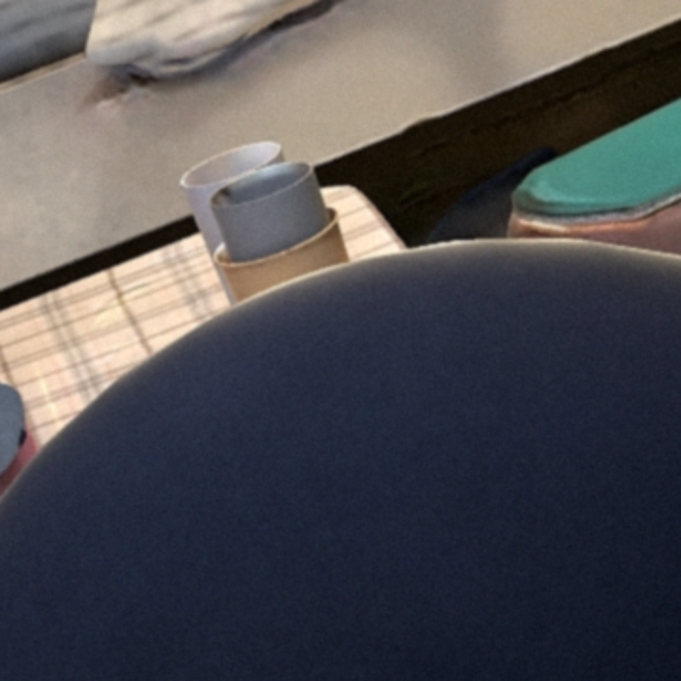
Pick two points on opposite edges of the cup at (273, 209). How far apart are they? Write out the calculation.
Actual size ≈ 7.1 cm
Opposite edges: (217, 228), (321, 194)
Apparent size = sqrt((321 - 217)^2 + (228 - 194)^2) = 109 px
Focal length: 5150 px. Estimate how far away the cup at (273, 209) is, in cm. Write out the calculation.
Distance from the camera = focal length * actual size / apparent size = 5150 * 7.1 / 109 = 335.5 cm
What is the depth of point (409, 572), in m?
2.49
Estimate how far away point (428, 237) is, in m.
5.16
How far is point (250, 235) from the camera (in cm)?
336.6
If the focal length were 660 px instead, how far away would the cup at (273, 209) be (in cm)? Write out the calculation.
Distance from the camera = focal length * actual size / apparent size = 660 * 7.1 / 109 = 43.0 cm
